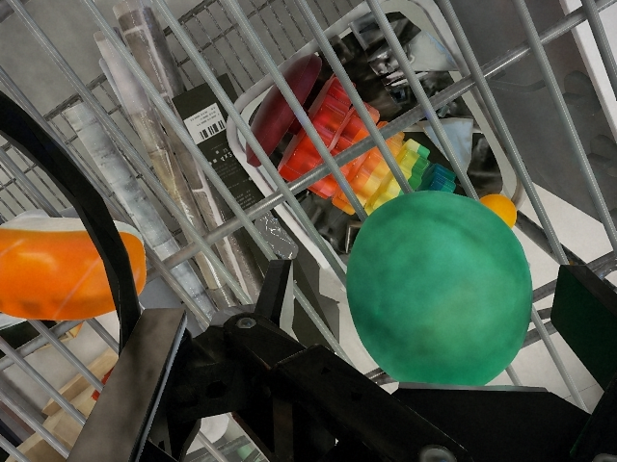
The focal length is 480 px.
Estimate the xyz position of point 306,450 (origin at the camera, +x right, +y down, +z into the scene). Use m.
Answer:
(-0.001, 0.047, 0.100)

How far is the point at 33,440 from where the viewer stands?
24.25 inches

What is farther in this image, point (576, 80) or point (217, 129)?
point (217, 129)

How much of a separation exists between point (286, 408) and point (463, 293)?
59mm

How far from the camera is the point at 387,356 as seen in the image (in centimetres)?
14.4

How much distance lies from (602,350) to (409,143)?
18.76 inches

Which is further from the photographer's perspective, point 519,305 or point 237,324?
point 519,305

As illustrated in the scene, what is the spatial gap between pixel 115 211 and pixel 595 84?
1.427 ft

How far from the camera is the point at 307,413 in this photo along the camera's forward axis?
0.10 m

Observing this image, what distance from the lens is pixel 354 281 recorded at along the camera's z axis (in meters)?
0.15

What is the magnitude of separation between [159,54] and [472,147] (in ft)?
1.48

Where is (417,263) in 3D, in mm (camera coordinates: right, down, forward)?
(30, 9, 132)

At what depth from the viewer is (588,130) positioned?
0.52 metres

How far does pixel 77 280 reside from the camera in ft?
0.52

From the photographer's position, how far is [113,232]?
0.10 m

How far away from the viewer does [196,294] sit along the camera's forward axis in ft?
2.63

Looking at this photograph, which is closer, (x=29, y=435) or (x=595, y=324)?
(x=595, y=324)
